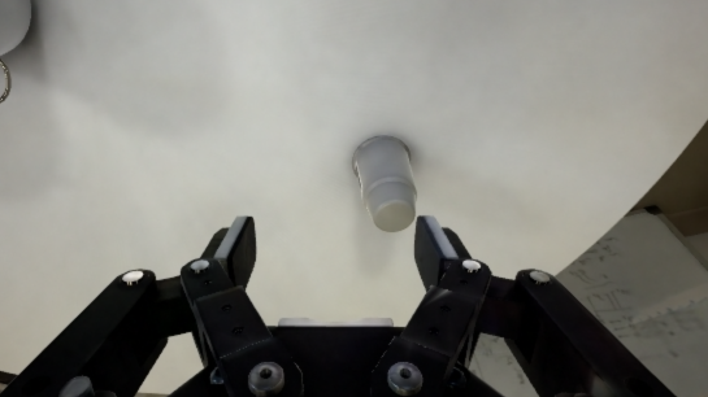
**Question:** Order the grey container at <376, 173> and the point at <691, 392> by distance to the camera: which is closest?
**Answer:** the grey container at <376, 173>

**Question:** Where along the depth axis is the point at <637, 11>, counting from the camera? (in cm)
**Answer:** 25.6 centimetres

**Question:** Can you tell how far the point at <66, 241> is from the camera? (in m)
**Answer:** 0.340 metres

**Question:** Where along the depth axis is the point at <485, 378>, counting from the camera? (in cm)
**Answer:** 112.0 centimetres

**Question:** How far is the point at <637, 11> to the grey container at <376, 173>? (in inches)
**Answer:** 7.7 inches

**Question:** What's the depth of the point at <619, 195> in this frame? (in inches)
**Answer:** 13.9 inches

